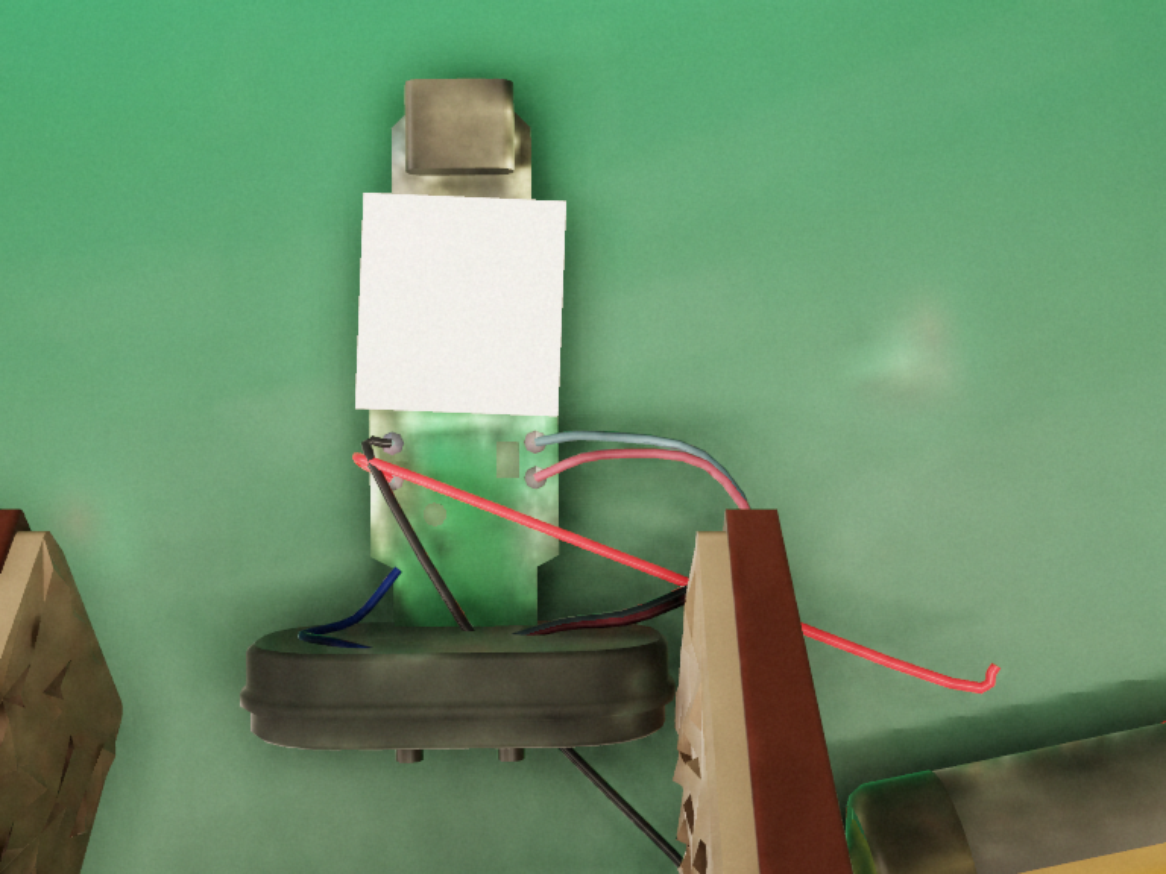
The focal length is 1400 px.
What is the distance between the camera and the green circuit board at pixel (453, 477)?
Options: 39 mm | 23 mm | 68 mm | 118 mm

118 mm

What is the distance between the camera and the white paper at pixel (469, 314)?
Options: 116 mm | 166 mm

116 mm

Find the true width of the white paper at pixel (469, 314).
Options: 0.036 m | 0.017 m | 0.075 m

0.017 m

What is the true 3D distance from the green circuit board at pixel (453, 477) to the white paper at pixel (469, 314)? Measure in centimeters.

1.4 cm

